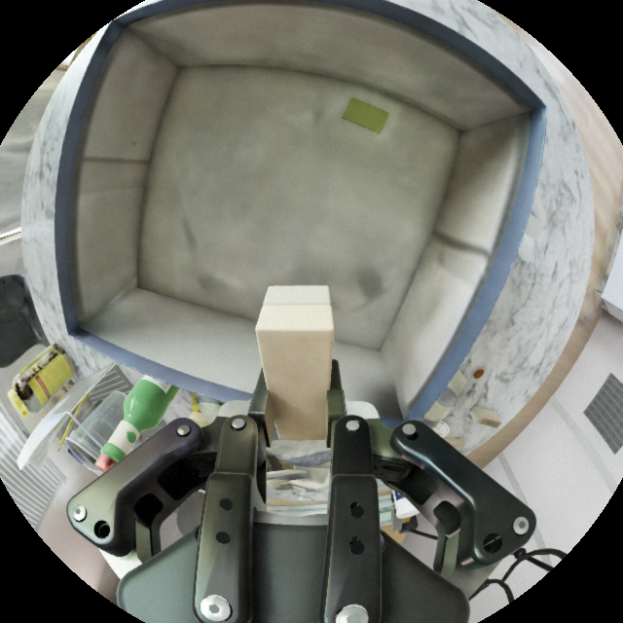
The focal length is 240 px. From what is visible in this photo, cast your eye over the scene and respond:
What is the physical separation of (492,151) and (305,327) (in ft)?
0.653

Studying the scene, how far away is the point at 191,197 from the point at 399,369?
0.261 metres

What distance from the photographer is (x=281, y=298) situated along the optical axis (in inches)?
3.52

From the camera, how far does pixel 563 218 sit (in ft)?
0.611

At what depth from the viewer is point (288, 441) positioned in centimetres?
28.7

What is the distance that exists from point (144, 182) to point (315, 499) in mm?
677

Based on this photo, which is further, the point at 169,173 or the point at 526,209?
the point at 169,173

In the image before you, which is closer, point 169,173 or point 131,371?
point 169,173

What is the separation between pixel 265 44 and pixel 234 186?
13.8 cm

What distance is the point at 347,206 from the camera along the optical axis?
0.205m

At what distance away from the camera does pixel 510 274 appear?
0.226 m

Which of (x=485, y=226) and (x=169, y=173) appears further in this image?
(x=169, y=173)

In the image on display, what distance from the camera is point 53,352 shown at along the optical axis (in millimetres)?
266

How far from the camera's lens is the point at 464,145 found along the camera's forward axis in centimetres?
16.0

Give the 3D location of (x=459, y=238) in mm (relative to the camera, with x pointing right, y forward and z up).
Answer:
(119, 164, 59)

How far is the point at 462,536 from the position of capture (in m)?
0.034

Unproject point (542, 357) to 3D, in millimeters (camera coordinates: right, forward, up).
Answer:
(404, 283, -81)
